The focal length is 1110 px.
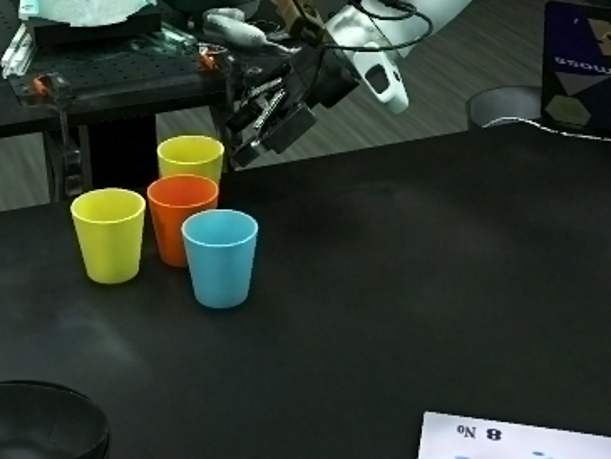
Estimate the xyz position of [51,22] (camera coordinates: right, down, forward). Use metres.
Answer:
(-0.334, -0.271, 1.449)

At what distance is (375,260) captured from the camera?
1.25 metres

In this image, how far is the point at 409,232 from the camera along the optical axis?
130.5 cm

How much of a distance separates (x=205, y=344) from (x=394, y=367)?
0.19 meters

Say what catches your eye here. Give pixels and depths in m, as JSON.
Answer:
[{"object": "white rounded cylinder", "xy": [228, 30], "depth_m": 1.540}, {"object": "laptop", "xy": [596, 67], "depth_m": 1.472}]

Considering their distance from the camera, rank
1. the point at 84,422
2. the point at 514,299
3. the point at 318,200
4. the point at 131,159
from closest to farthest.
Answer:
the point at 84,422
the point at 514,299
the point at 318,200
the point at 131,159

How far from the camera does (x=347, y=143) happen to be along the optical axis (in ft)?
10.68

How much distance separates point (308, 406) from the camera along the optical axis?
3.342 ft

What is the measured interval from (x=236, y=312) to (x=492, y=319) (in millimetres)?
264

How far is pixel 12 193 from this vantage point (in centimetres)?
294.5

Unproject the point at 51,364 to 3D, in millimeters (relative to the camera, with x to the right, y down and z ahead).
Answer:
(-244, 129, 1067)

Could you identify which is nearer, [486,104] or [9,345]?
[9,345]

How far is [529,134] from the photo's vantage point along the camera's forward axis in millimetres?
1552

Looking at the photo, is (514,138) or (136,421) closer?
(136,421)

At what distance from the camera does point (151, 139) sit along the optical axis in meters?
1.53

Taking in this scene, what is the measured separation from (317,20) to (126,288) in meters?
0.35

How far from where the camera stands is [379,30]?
1.22 meters

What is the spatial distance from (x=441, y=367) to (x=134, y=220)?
0.35 metres
